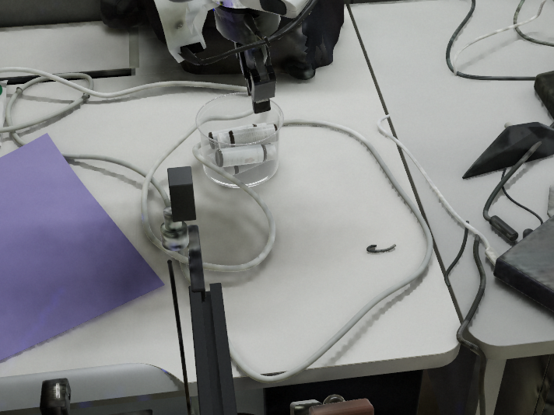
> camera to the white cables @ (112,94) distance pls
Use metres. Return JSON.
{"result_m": 1.34}
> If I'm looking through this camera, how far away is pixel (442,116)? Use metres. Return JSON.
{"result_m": 1.31}
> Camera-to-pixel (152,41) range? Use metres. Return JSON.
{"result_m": 1.47}
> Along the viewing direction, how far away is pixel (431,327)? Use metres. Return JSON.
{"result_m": 1.02}
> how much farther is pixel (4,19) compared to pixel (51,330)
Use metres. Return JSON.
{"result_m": 0.47}
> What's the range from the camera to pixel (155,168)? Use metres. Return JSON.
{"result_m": 1.18}
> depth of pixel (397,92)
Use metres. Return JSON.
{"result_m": 1.36}
